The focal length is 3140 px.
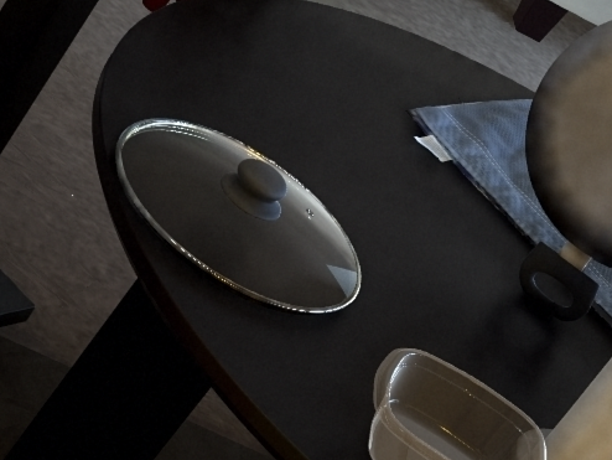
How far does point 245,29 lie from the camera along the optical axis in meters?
3.333

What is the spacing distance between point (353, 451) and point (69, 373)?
0.966 metres

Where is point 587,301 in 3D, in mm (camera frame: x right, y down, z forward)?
(284, 72, 3173)

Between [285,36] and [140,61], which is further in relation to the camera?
[285,36]

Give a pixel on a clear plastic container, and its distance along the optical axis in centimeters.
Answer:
[425,437], 286.5 centimeters

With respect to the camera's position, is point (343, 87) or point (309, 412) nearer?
point (309, 412)

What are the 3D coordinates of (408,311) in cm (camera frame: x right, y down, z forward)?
(9.9, 7.9, 303.9)

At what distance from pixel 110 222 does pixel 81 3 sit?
3.028 ft

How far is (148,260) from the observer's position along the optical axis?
283.6cm

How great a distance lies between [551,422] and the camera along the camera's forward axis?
3027 mm

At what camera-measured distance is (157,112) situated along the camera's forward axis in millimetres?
3072

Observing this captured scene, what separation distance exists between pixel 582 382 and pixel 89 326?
119.7 cm

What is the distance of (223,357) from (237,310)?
0.089 meters

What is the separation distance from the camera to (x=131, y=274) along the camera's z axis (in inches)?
171.38

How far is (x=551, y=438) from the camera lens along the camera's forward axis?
113.86 inches

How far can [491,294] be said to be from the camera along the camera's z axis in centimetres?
316.8

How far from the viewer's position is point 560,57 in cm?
316.0

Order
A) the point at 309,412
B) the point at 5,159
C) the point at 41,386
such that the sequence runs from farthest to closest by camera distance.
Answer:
the point at 5,159
the point at 41,386
the point at 309,412

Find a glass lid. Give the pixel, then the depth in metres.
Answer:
(271, 211), 2.955 metres
